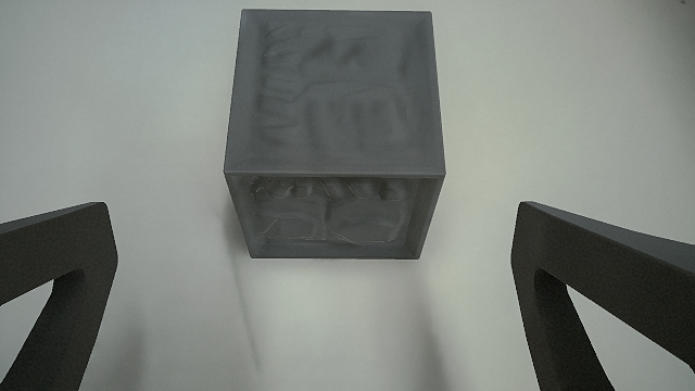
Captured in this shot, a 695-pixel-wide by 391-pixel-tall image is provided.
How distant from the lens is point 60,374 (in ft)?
0.328

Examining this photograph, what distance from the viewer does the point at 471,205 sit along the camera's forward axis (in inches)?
7.95

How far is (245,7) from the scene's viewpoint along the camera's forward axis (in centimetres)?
24.3

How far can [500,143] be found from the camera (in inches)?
8.42

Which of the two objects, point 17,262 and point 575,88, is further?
point 575,88

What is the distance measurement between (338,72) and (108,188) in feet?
0.304

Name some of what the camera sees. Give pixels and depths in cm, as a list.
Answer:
- dark grey block [371, 89]: 15.8 cm

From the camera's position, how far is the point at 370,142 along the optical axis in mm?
151

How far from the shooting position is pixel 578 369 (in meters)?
0.099

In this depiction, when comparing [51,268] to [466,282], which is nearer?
[51,268]

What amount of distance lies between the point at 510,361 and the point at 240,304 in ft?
0.268

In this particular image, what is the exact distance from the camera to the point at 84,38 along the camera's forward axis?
0.234 m

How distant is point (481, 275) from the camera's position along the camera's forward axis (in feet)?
0.624

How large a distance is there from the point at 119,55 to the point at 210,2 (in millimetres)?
42

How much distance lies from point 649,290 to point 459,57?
17.5 cm

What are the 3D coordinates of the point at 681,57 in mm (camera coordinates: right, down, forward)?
(129, -53, 234)

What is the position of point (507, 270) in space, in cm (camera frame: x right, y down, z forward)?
(5.0, 2.4, 19.1)

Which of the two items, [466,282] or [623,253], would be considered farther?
[466,282]
